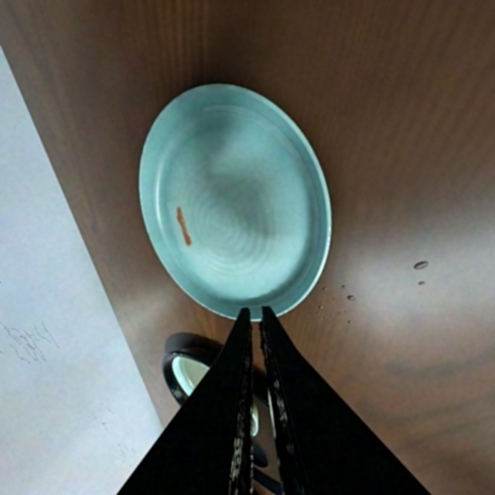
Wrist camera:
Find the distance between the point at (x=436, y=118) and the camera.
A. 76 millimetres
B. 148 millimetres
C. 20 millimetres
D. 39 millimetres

A

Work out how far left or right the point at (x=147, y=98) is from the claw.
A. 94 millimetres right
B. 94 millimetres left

B

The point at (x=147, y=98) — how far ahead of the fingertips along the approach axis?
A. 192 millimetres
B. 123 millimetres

B

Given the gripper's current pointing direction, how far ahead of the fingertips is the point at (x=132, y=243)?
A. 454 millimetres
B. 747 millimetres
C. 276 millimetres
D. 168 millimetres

D

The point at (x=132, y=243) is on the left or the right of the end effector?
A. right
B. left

B

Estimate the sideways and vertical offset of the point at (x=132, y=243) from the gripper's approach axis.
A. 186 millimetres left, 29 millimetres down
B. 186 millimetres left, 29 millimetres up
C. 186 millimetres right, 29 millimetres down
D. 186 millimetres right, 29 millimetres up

A

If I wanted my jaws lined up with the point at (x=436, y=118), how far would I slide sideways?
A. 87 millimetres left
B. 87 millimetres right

B

